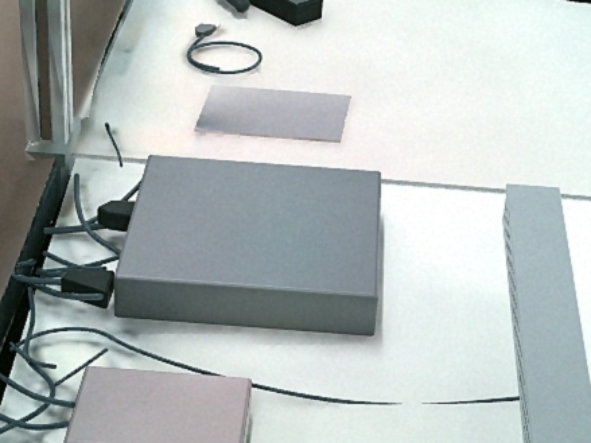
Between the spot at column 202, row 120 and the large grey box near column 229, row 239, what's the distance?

The distance is about 0.31 m.

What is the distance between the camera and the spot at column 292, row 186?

Close to 1.52 m.

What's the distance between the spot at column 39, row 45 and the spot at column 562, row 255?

That's roughly 0.52 m.

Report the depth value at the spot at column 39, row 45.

Looks like 1.57 m.

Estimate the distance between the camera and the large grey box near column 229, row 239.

About 1.44 m from the camera.

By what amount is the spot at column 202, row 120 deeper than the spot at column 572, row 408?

Roughly 0.46 m.

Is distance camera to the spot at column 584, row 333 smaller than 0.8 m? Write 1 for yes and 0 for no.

0

